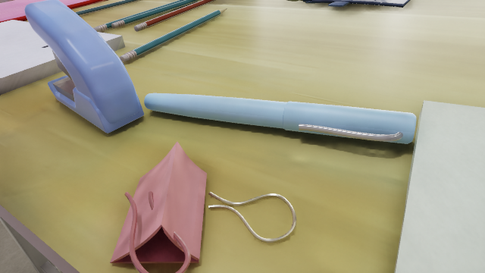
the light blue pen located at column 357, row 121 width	1.3 centimeters
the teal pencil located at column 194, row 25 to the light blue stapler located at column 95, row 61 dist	20.2 centimeters
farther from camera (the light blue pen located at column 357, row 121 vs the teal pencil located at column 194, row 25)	The teal pencil
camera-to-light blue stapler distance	17.1 centimeters
